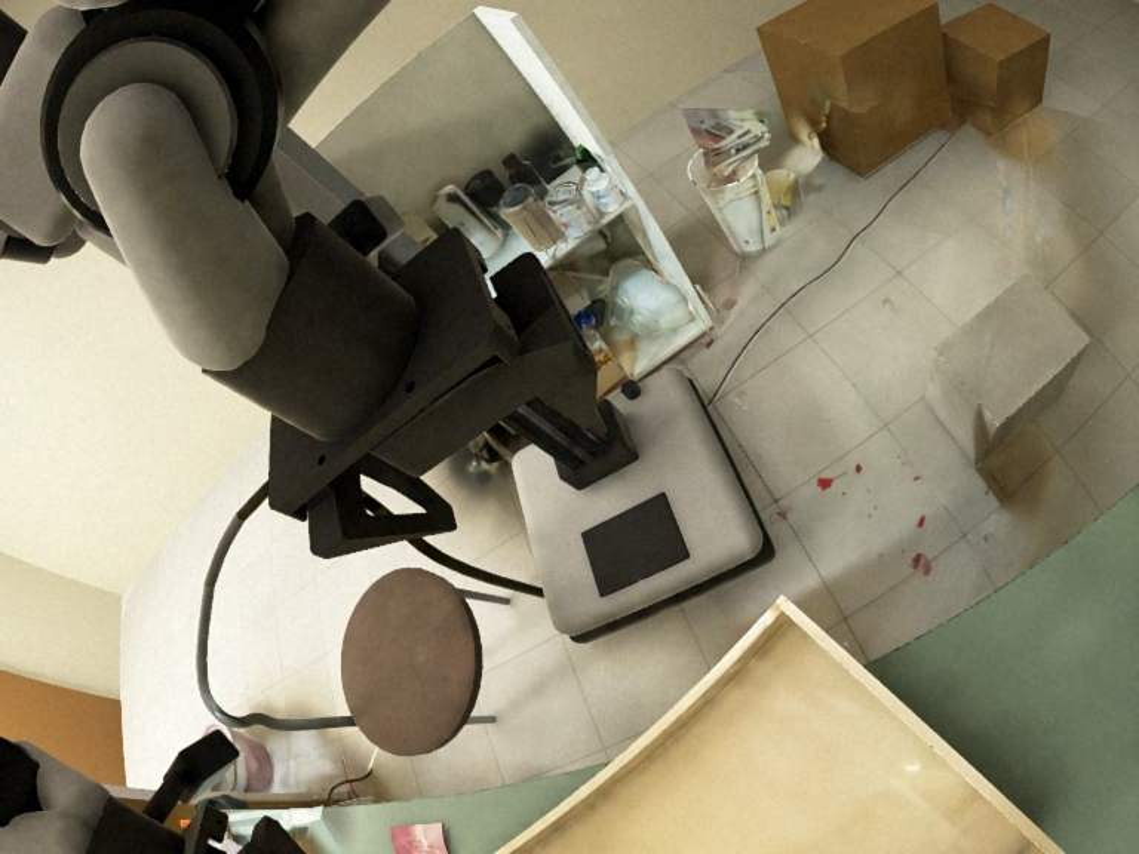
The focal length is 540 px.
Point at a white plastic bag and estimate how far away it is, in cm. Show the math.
Pixel: (665, 309)
Opposite edges: (608, 286), (687, 315)
Size in pixels = √((687 − 608)² + (315 − 286)²) = 84 px
Real size ≈ 21.5 cm
Depth = focal length × real size ÷ size in pixels = 540 × 21.5 ÷ 84 = 138.2 cm
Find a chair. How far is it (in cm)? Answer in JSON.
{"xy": [435, 630], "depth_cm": 86.1}
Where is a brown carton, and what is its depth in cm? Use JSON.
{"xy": [1007, 77], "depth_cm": 95.2}
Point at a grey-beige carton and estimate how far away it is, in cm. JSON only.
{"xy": [1037, 365], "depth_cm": 72.9}
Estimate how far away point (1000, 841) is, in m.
0.166
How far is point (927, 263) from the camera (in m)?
1.136
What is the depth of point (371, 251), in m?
0.208
